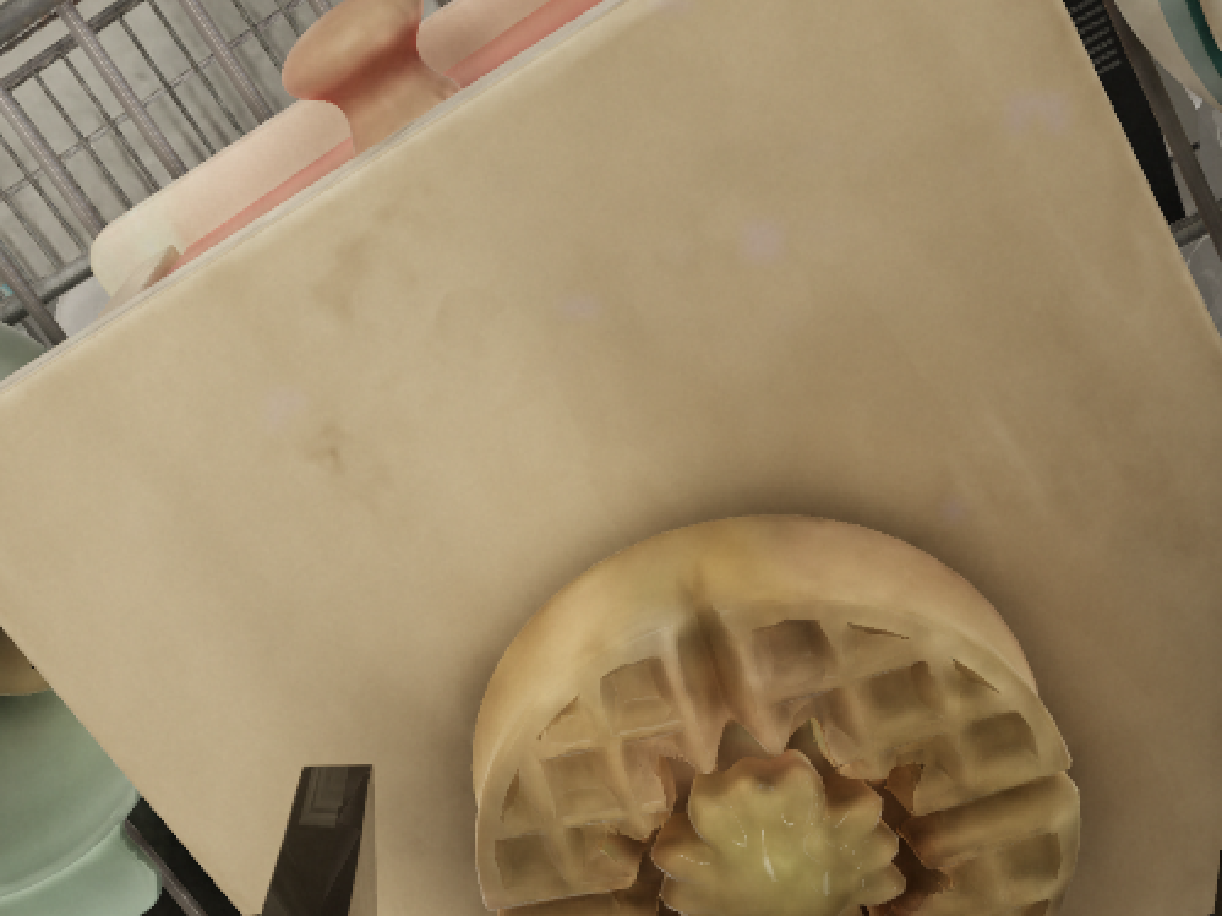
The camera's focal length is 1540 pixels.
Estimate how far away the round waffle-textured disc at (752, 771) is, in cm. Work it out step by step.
Physical size ≈ 6.8 cm
Endpoints: (472, 771), (1064, 771)
Apparent size = 1064 - 472 = 592 px
Depth = focal length × physical size / apparent size = 1540 × 6.8 / 592 = 17.7 cm
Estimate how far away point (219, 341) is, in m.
0.186
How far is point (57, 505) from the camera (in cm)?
19.6
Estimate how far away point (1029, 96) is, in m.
0.169
